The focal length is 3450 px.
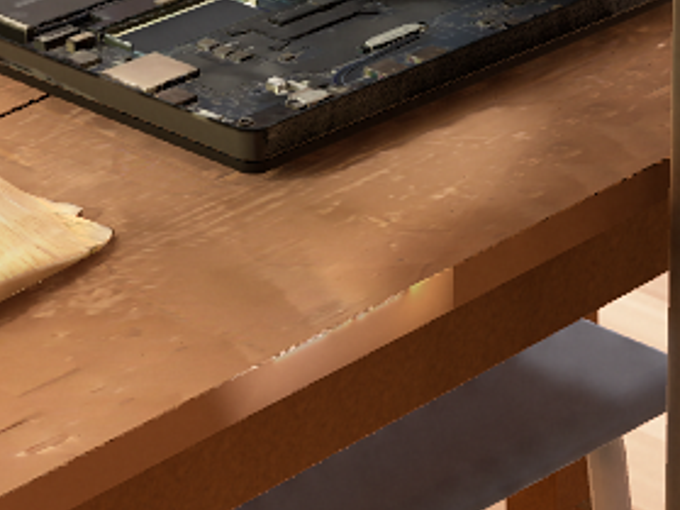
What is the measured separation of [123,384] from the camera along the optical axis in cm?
121.7

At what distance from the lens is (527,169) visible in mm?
1373

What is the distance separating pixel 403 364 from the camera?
136.7 centimetres

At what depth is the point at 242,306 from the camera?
127.0cm

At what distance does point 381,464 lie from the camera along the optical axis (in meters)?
1.766

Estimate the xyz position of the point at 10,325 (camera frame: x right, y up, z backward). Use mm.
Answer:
(-120, -26, -1260)

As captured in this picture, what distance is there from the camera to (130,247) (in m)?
1.317

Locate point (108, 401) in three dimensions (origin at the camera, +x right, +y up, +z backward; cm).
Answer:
(-8.1, -5.1, -120.6)

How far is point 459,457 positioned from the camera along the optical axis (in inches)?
69.71

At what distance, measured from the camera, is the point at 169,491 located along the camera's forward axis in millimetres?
1283

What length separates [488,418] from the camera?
1807 mm

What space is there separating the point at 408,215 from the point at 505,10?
175mm

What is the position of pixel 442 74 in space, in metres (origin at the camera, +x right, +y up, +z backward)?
(0.042, 0.075, -1.427)

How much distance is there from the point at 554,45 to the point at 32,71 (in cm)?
22.3

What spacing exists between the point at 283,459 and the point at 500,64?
0.222 metres
